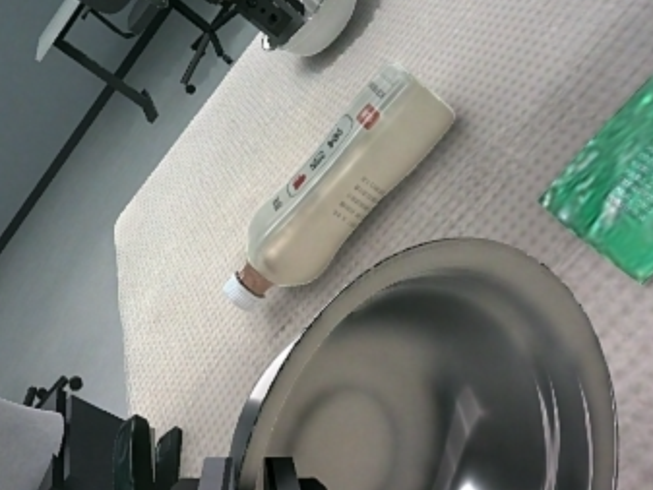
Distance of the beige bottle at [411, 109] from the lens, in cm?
I'd say 54 centimeters.
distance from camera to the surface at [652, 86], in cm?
Depth: 43 centimeters.
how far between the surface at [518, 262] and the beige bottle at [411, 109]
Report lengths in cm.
Looks like 35 centimeters.
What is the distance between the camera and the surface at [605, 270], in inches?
It's about 15 inches away.
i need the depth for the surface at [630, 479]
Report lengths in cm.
It's about 32 centimeters away.
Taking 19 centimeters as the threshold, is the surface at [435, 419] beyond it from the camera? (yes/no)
Yes
